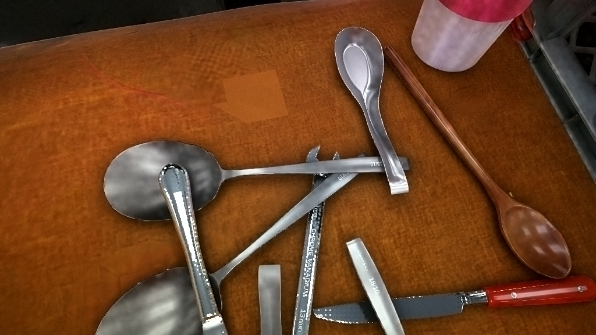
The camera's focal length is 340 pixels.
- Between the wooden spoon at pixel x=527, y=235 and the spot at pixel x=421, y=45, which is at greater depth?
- the spot at pixel x=421, y=45
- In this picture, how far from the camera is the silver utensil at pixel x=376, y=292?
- 22.3 centimeters
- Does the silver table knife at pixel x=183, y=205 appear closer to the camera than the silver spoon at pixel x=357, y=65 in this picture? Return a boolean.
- true
